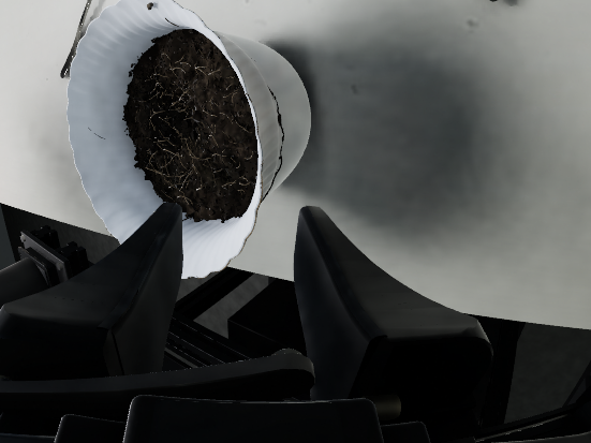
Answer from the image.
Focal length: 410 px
the surface at [537, 412] observed depth - 99.7cm.
estimated 3D distance, the white pot at [121, 20] to the surface at [506, 209] - 19.4cm.
the white pot at [121, 20] range from camera - 14.9cm.
the surface at [375, 2] distance from the surface at [141, 52] - 11.6cm.
the surface at [525, 344] depth value - 95.8cm.
nearest to cam (the surface at [375, 2]|the surface at [71, 422]) - The surface at [71, 422].
the surface at [506, 209] distance to camera - 17.7cm.
